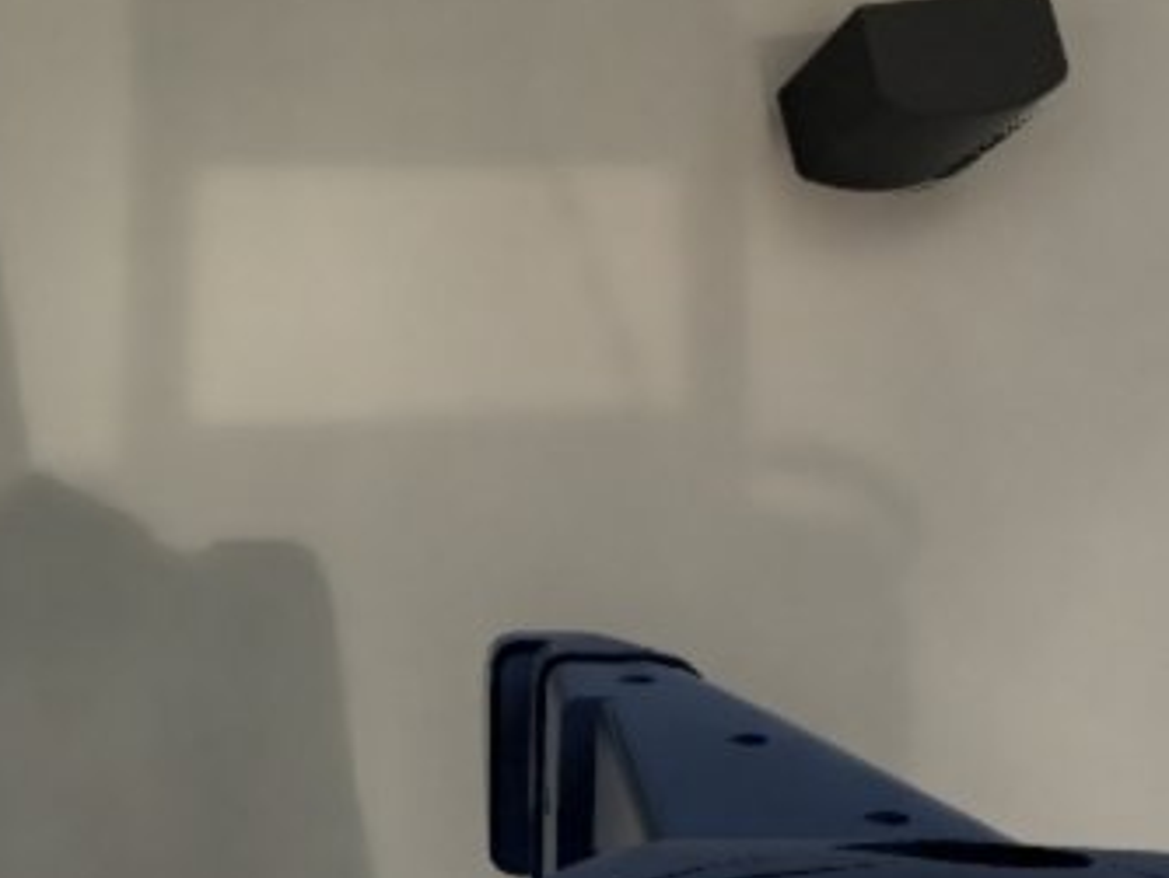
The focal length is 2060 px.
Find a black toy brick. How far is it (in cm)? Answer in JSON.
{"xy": [890, 68], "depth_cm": 15.4}
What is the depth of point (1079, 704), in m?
0.164
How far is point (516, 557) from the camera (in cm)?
15.8
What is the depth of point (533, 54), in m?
0.166
